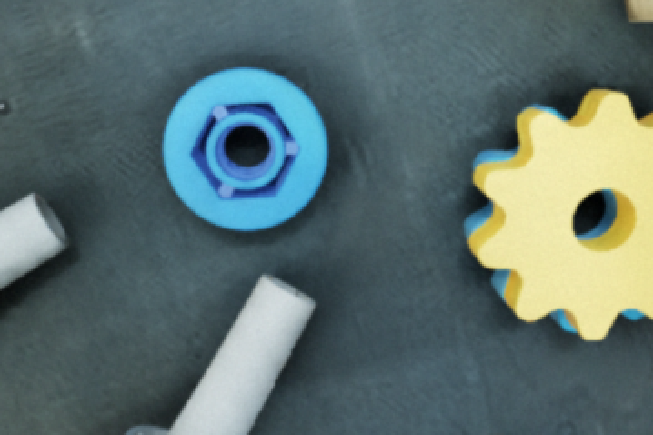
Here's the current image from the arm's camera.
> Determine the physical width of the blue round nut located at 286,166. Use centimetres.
about 3.4 cm
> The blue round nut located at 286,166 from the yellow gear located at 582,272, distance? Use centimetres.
about 6.7 cm
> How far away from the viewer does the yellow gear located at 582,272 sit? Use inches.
about 6.0 in
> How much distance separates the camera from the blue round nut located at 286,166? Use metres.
about 0.159 m
